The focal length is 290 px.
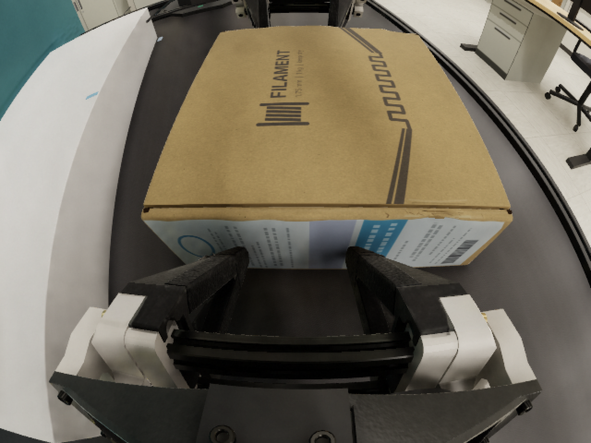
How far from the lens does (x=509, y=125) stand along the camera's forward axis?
24.7cm

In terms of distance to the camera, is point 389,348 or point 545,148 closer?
point 389,348

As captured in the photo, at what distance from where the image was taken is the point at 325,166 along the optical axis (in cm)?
13.9

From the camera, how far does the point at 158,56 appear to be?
0.355 m

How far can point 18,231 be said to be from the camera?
0.133 meters

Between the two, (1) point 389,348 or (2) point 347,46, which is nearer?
(1) point 389,348

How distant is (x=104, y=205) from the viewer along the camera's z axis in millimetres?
200

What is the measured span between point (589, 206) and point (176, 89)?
200.4 centimetres

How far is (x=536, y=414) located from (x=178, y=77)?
0.498 metres

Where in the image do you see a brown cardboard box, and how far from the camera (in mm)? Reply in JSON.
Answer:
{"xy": [339, 147], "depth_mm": 146}

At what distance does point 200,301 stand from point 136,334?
0.104 ft

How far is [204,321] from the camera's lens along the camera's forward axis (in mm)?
123

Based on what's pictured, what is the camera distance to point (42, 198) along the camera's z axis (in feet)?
0.475

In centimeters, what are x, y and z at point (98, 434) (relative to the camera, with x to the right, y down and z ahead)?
(-11.8, 12.7, 10.7)

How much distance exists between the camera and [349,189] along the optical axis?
0.433 ft

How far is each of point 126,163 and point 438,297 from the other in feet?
0.915

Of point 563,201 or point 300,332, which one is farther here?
point 563,201

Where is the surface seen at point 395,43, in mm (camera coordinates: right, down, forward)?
(89, -158, 209)
